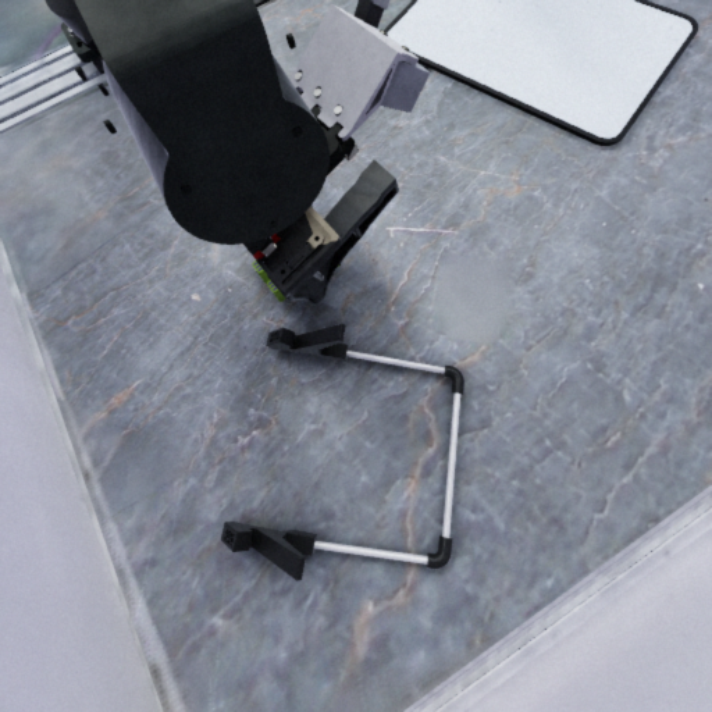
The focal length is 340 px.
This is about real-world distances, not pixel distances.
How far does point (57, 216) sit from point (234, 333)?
0.26 meters

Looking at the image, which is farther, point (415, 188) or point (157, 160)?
point (415, 188)

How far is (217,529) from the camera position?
0.28m

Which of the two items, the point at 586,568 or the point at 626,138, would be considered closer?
the point at 586,568

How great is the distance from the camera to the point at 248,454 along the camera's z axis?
0.30 metres

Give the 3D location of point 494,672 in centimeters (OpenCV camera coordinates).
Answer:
(10.3, 23.5, 25.5)

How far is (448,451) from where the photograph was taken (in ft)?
0.94

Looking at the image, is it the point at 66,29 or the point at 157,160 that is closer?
the point at 157,160

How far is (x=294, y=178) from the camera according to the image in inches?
4.79

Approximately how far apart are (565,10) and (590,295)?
0.36m

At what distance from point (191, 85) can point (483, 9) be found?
523 millimetres

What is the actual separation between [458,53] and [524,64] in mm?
76

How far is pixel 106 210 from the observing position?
377mm

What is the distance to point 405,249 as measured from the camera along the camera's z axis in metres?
0.34

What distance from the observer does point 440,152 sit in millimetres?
367

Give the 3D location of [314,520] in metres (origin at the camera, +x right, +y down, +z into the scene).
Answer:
(-0.033, 0.133, 0.278)

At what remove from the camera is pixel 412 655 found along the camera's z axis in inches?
9.80
